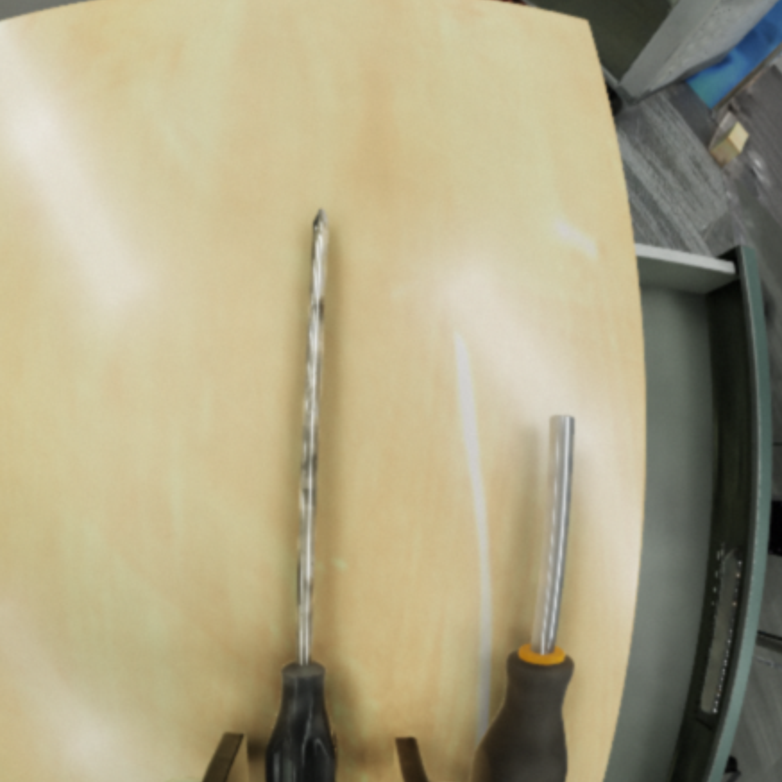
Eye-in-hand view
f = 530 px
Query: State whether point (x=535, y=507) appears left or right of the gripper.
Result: right
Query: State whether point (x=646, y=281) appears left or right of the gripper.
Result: right
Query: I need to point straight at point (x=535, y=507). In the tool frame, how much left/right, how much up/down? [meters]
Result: 0.07 to the right, then 0.09 up
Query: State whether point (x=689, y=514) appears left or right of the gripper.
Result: right
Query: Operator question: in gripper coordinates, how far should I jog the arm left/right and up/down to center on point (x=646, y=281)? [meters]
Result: 0.26 to the right, then 0.24 up
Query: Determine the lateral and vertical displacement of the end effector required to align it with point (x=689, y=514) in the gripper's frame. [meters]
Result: 0.30 to the right, then 0.04 up
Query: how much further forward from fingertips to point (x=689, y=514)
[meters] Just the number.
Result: 0.22
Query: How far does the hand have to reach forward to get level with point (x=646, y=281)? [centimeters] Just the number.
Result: 21
